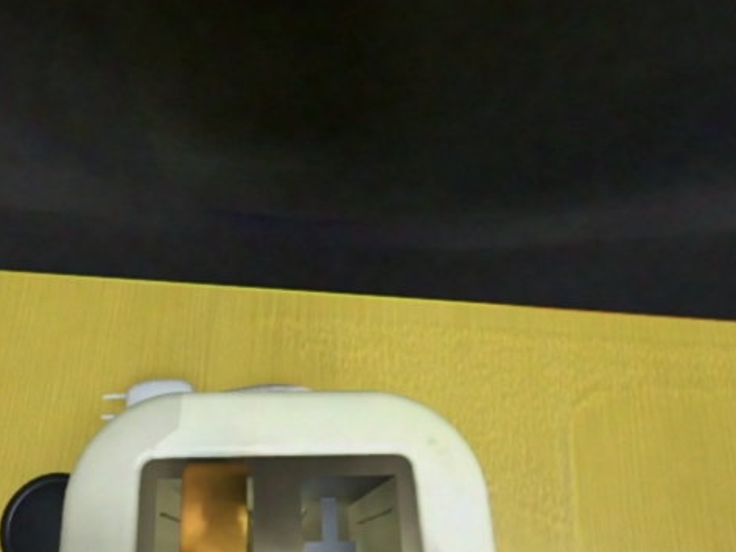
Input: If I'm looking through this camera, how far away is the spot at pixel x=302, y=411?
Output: Close to 0.180 m.
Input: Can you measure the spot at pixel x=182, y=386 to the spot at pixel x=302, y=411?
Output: Roughly 0.171 m in a straight line.
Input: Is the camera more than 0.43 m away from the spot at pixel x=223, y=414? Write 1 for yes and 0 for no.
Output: 0
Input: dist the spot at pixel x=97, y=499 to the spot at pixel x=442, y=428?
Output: approx 0.104 m
